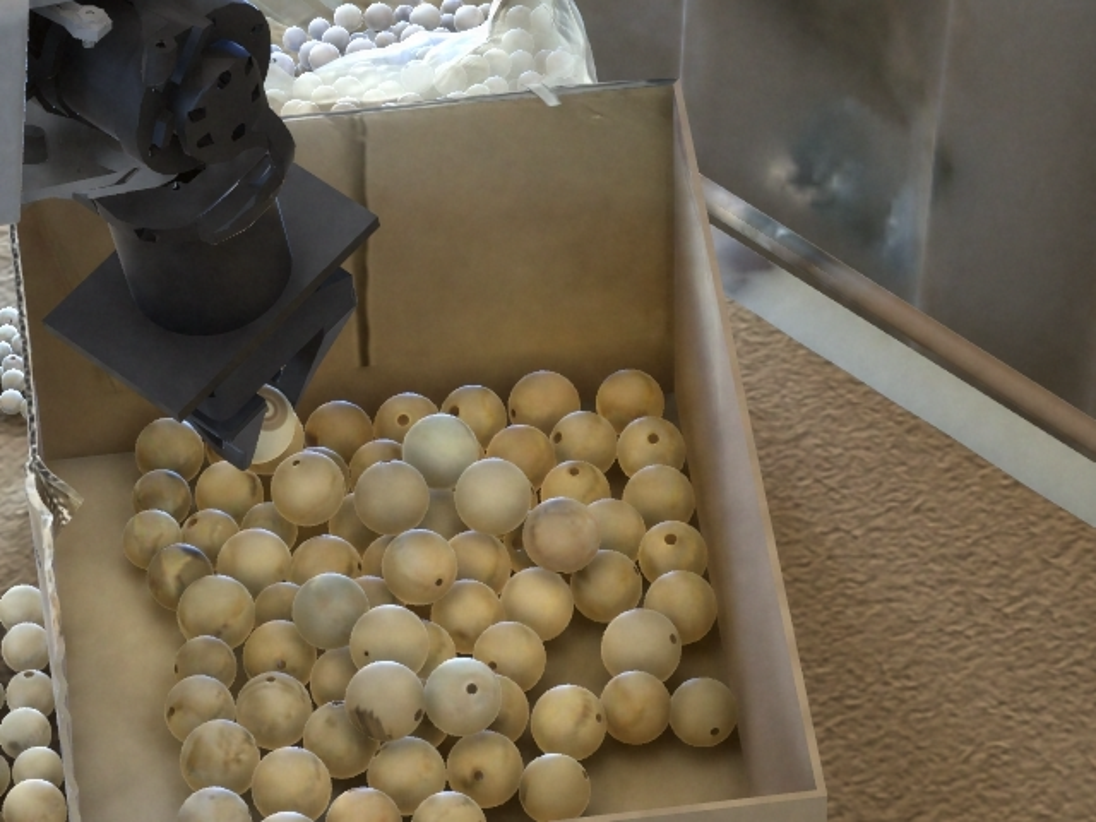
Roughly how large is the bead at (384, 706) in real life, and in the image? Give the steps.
True size ~ 3.0 cm
Endpoints: (384, 661), (384, 741)
Size in pixels = 741 - 661 = 80 px
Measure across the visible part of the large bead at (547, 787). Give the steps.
True size ~ 2.7 cm
Endpoints: (519, 787), (590, 787)
Size in pixels = 590 - 519 = 71 px
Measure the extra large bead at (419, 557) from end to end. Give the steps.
True size ~ 2.9 cm
Endpoints: (419, 529), (419, 604)
Size in pixels = 604 - 529 = 75 px
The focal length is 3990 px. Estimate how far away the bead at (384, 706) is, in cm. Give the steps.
Distance = focal length * true size / size in pixels = 3990 * 3.0 / 80 = 149.6 cm
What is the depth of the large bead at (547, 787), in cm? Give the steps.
Distance = focal length * true size / size in pixels = 3990 * 2.7 / 71 = 151.7 cm
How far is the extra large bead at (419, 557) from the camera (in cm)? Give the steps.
Distance = focal length * true size / size in pixels = 3990 * 2.9 / 75 = 154.3 cm
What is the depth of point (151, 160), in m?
1.260
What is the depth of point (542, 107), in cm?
156.4
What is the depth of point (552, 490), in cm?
160.1
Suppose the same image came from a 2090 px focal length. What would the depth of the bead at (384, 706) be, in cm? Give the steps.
Distance = focal length * true size / size in pixels = 2090 * 3.0 / 80 = 78.4 cm
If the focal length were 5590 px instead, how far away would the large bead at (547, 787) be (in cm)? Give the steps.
Distance = focal length * true size / size in pixels = 5590 * 2.7 / 71 = 212.6 cm
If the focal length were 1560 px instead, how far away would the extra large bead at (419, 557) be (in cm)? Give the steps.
Distance = focal length * true size / size in pixels = 1560 * 2.9 / 75 = 60.3 cm
